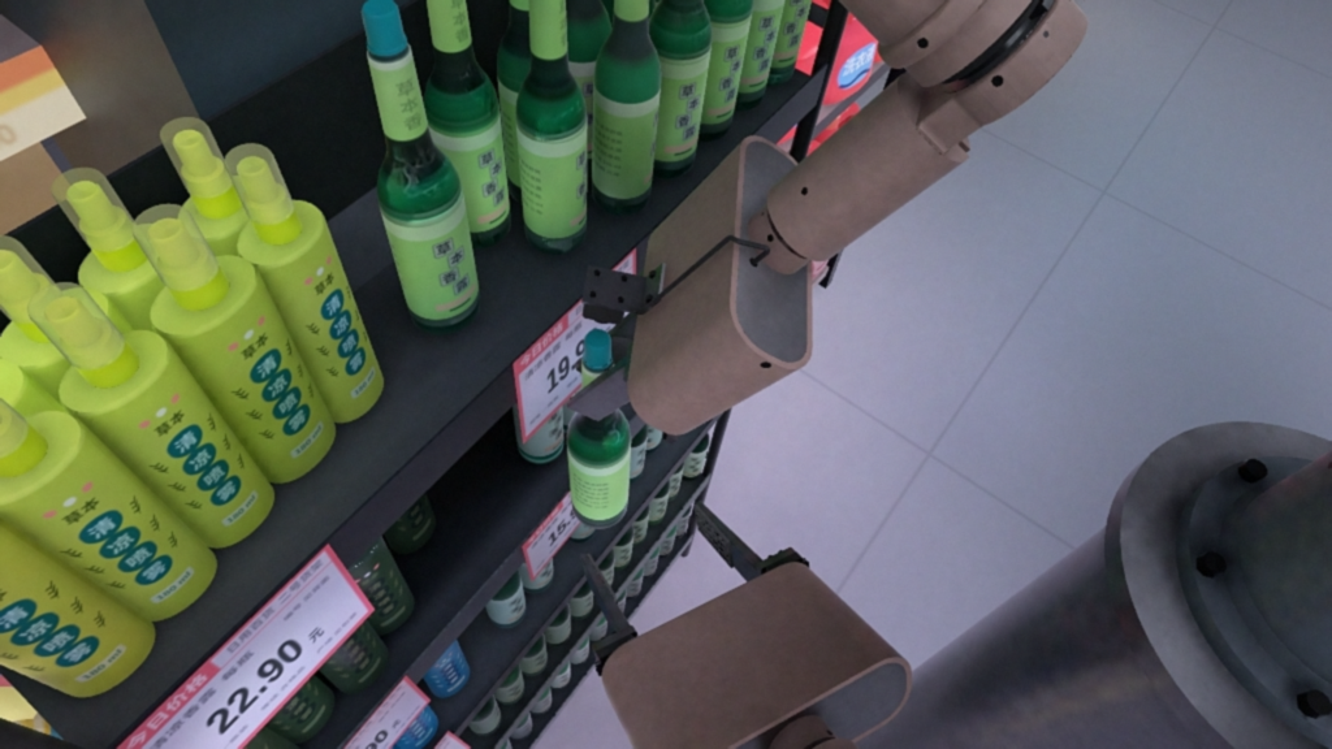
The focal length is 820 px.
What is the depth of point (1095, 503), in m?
2.019
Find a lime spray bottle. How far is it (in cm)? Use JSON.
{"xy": [120, 514], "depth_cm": 39.1}
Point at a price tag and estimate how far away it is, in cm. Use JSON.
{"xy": [329, 604], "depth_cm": 51.3}
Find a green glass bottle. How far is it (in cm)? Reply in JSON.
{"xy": [609, 485], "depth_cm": 63.4}
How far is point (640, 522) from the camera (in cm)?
134.1
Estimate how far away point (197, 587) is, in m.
0.472
